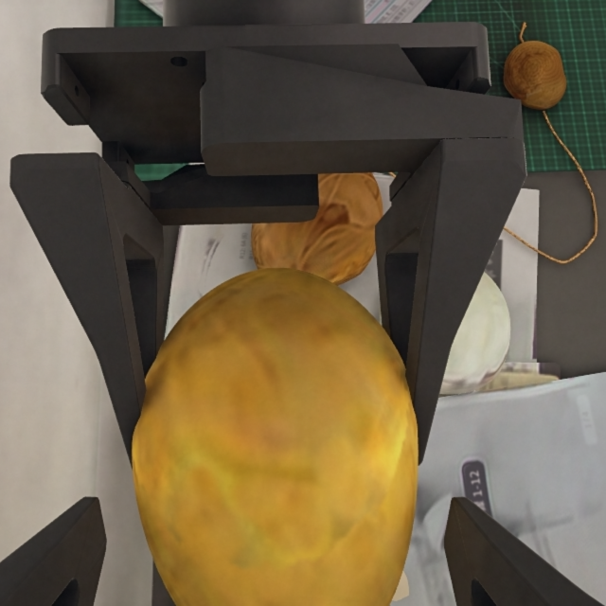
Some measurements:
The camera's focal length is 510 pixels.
[request] Should the TCP slide left or right to align with the point at (69, 325)?
[reply] Left
[request] Looking down the gripper's axis, how far ahead of the tips is the point at (69, 325) (cm)?
[reply] Approximately 25.1 cm
[request] How far does the point at (487, 258) sit from the gripper fingertips (cm)?
[reply] Approximately 7.3 cm
